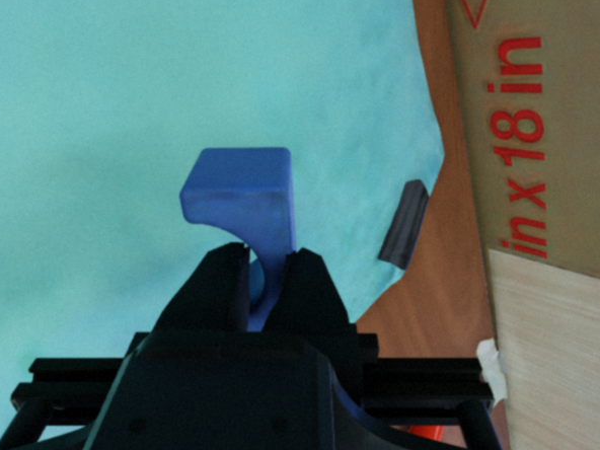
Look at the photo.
### Is it the case that the spot at pixel (486, 220) is closer to the camera than the spot at pixel (297, 55)?
No.

### Is it the case that the spot at pixel (224, 302) is closer to the camera than the spot at pixel (445, 139)?
Yes.

### Does the spot at pixel (434, 448) sit beyond the 0.15m mark from the camera?
No.

### Nearer to camera: the spot at pixel (228, 225), or the spot at pixel (560, 203)? Answer in a sentence.
Of the spot at pixel (228, 225) and the spot at pixel (560, 203), the shallower in depth is the spot at pixel (228, 225).

